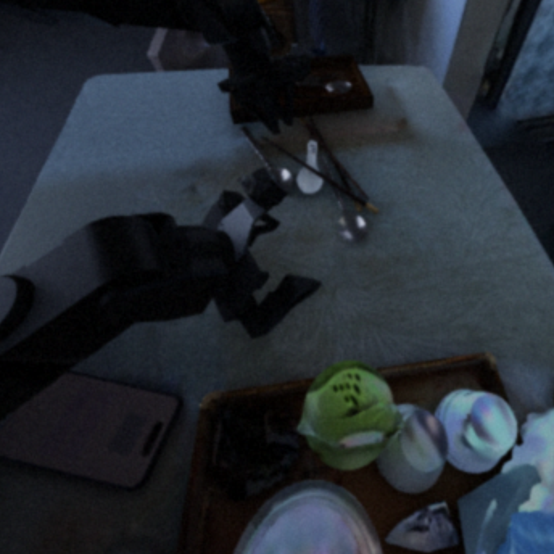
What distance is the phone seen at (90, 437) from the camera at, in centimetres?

41.4

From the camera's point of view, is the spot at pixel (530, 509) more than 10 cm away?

yes

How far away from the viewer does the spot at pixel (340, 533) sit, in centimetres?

24.1

